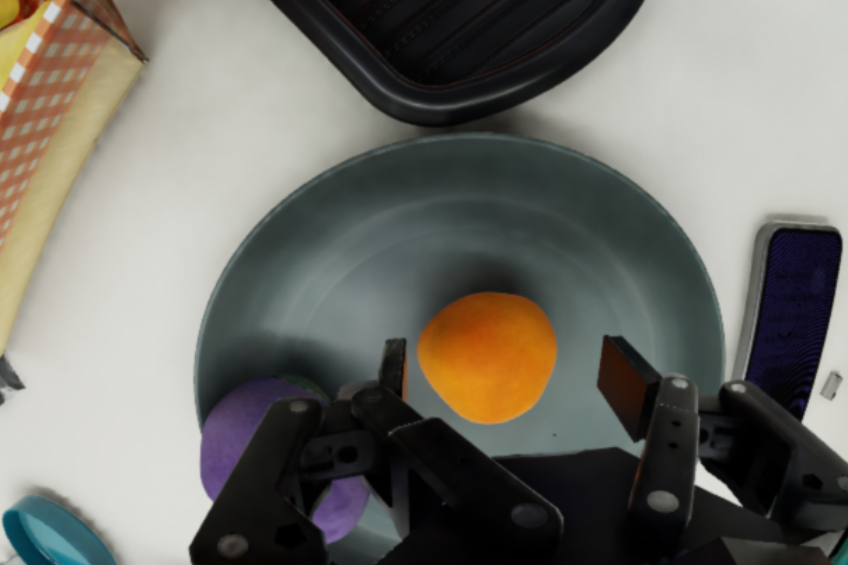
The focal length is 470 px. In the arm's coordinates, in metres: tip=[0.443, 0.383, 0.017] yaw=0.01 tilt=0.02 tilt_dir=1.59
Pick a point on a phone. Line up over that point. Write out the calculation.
Phone: pixel (789, 307)
Going straight down, the gripper lands at: (487, 316)
Offset right in the image ≈ 0.176 m
Offset up in the image ≈ 0.002 m
Image right, in the arm's axes = (cos(yaw), sin(yaw)) = (cos(0.01), sin(0.01)) = (1.000, 0.010)
Image up, in the arm's axes = (-sin(yaw), cos(yaw)) = (-0.010, 1.000)
Move = offset right × image right + offset up × image up = 0.176 × (1.000, 0.010) + 0.002 × (-0.010, 1.000) = (0.176, 0.004) m
Target = tip + move = (0.443, 0.383) + (0.176, 0.004) = (0.619, 0.387) m
Length of the move = √(0.176² + 0.004²) = 0.176 m
Already lined up (within 0.02 m)? 0.176 ≥ 0.02, so no
